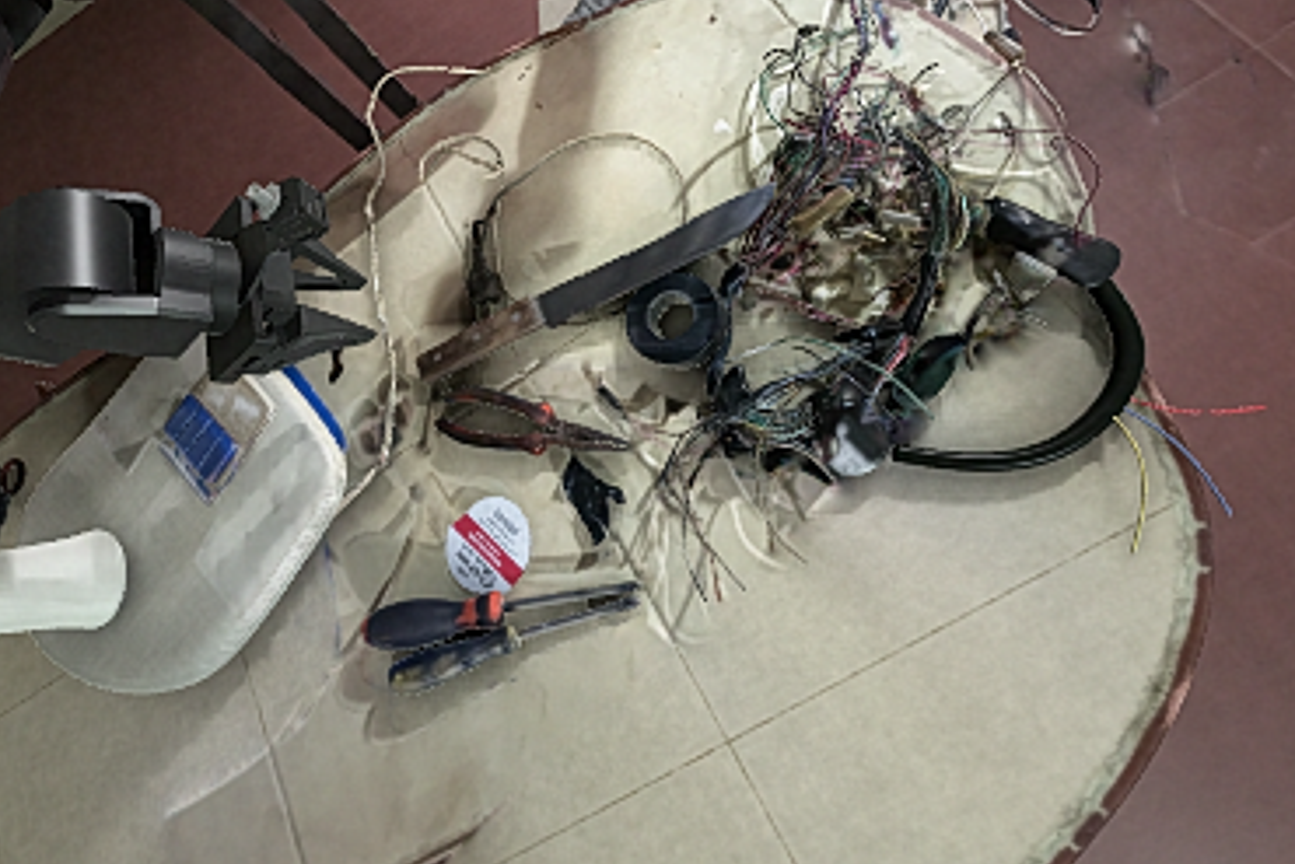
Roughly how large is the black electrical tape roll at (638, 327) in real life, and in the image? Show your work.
Actual size ≈ 7.9 cm
Edges: (623, 320), (728, 320)
Apparent size = 728 − 623 = 105 px
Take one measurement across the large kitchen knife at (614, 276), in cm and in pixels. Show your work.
Actual size ≈ 30.5 cm
Edges: (420, 370), (769, 202)
Apparent size = √((769 − 420)² + (370 − 202)²) = 387 px
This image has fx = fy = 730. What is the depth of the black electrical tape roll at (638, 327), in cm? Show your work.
Depth = focal length × actual size / apparent size = 730 × 7.9 / 105 = 54.9 cm
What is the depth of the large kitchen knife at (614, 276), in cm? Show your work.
Depth = focal length × actual size / apparent size = 730 × 30.5 / 387 = 57.5 cm
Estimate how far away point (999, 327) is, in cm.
48.0
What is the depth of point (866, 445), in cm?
47.1
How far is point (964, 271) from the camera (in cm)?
49.7
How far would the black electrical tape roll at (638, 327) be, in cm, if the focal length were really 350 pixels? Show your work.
Depth = focal length × actual size / apparent size = 350 × 7.9 / 105 = 26.3 cm
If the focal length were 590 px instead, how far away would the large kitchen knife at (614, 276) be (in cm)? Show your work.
Depth = focal length × actual size / apparent size = 590 × 30.5 / 387 = 46.5 cm
